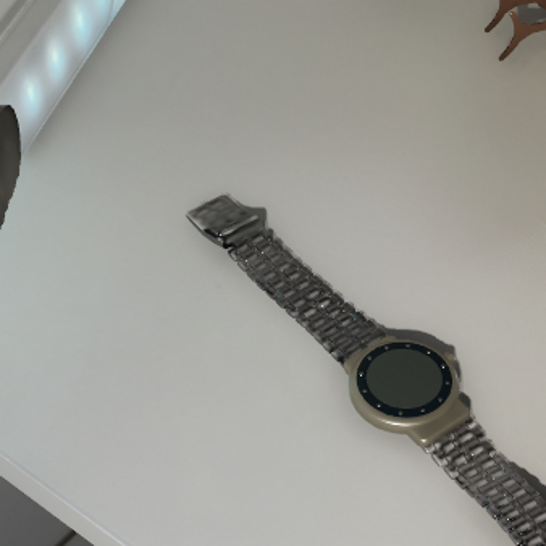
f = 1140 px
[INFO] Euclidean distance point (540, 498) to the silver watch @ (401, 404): 0.05 metres
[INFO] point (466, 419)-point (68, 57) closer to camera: point (466, 419)
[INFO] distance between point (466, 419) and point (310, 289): 0.07 metres
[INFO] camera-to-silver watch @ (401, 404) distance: 0.34 metres
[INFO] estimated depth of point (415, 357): 0.35 metres
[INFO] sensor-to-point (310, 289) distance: 0.38 metres
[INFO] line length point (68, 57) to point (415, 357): 0.20 metres
